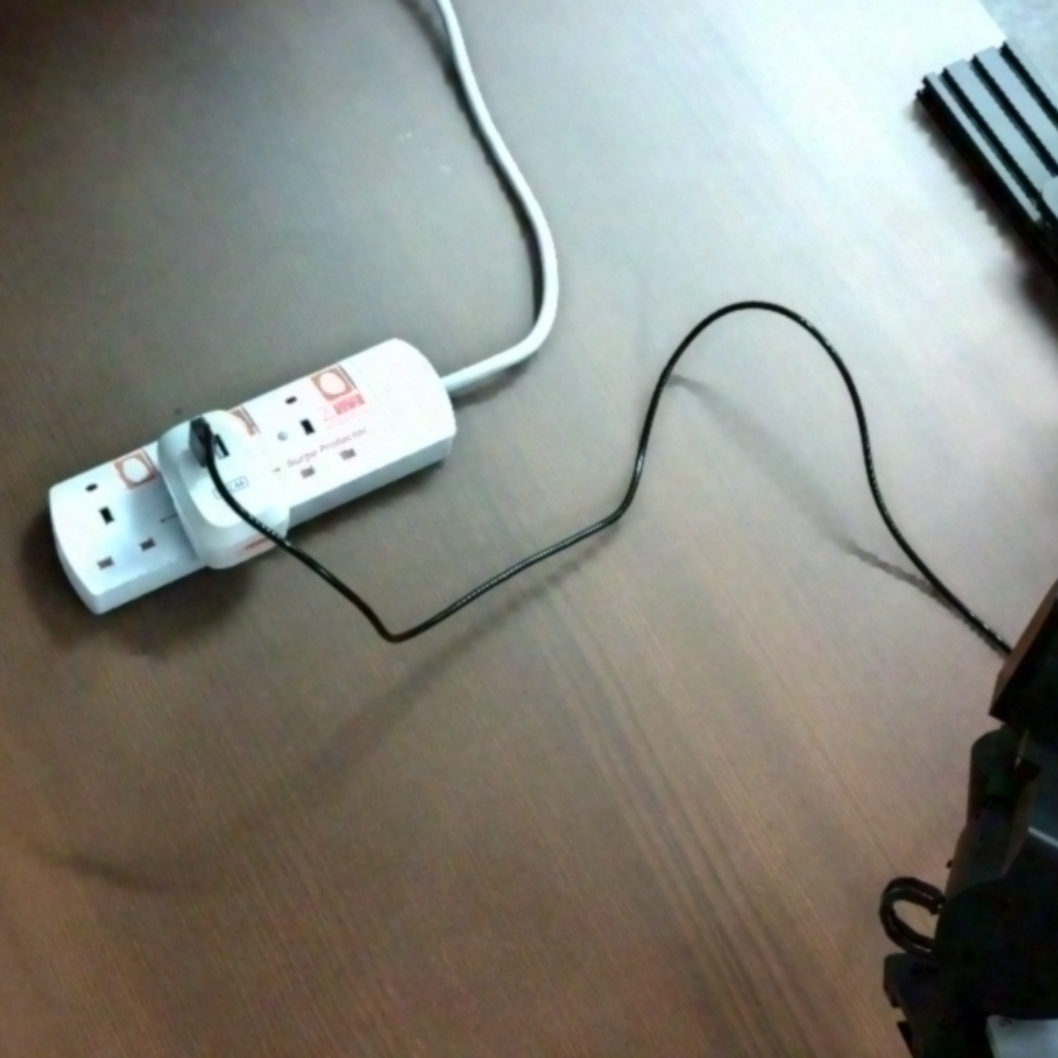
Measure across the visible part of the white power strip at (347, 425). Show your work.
True size ≈ 6.6 cm
Opposite edges: (322, 369), (376, 488)
Size in the image = sqrt((376 - 322)^2 + (488 - 369)^2) = 131 px
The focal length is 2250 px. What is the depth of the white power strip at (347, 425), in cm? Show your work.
Depth = focal length * true size / size in the image = 2250 * 6.6 / 131 = 113.4 cm
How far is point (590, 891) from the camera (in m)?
1.03
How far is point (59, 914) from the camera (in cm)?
101.7
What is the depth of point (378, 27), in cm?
124.2
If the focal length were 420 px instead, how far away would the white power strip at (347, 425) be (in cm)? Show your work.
Depth = focal length * true size / size in the image = 420 * 6.6 / 131 = 21.2 cm
